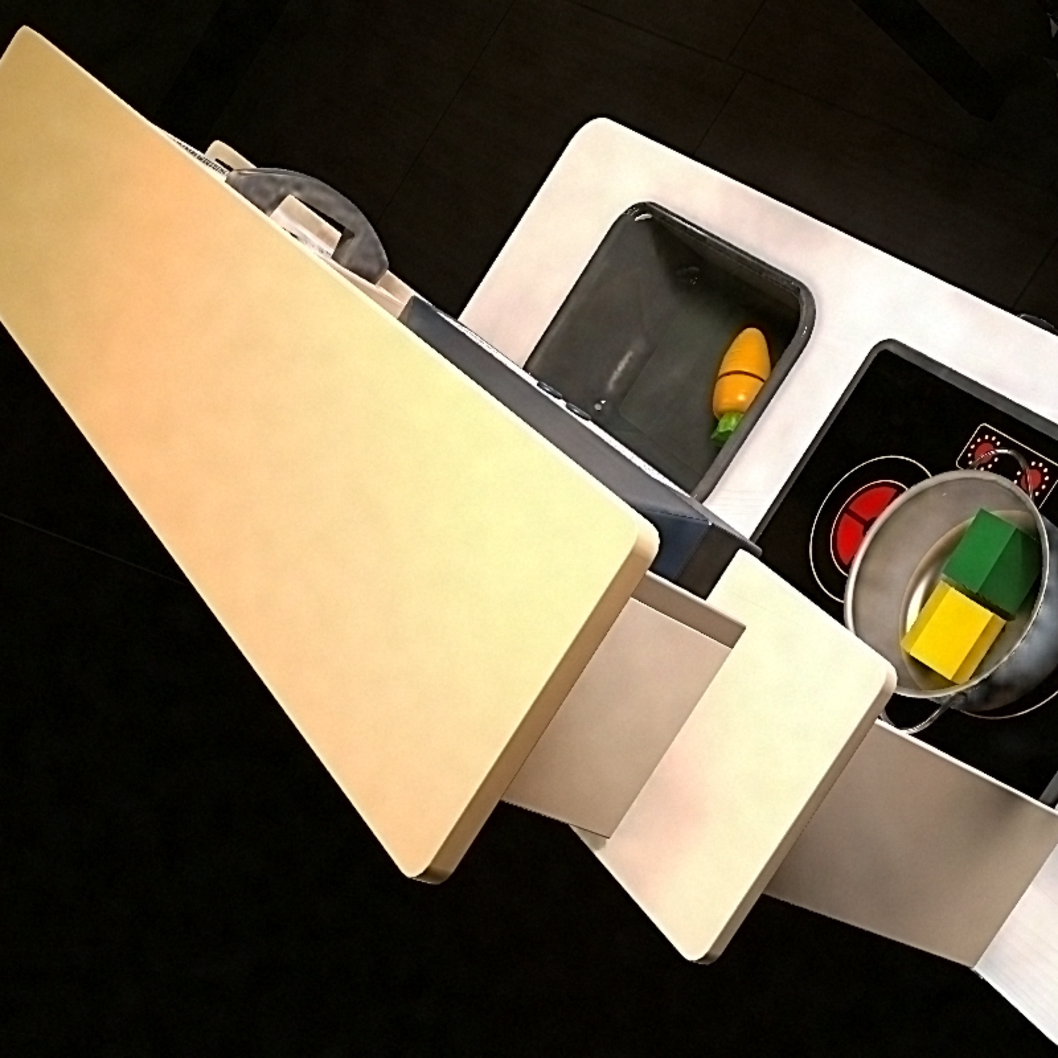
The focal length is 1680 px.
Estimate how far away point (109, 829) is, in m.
2.013
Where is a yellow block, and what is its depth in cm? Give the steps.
Pixel: (970, 634)
Edges: (930, 667), (973, 600)
Size in the image = sqrt((973 - 930)^2 + (667 - 600)^2) = 80 px
Real size ≈ 4.1 cm
Distance from the camera = focal length * real size / size in the image = 1680 * 4.1 / 80 = 86.1 cm
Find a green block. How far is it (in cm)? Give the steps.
Pixel: (995, 558)
Edges: (961, 539), (1033, 583)
Size in the image = sqrt((1033 - 961)^2 + (583 - 539)^2) = 84 px
Real size ≈ 4.5 cm
Distance from the camera = focal length * real size / size in the image = 1680 * 4.5 / 84 = 90.0 cm
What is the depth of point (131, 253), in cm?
79.0
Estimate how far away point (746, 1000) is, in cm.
160.0
